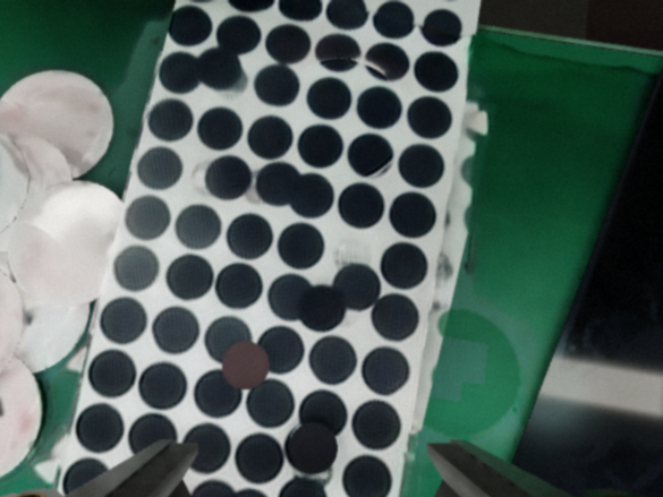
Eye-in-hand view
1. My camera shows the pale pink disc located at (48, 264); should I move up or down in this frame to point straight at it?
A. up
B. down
A. up
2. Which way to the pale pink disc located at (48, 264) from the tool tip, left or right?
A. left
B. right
A. left
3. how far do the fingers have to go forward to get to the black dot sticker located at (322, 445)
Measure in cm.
1.3 cm
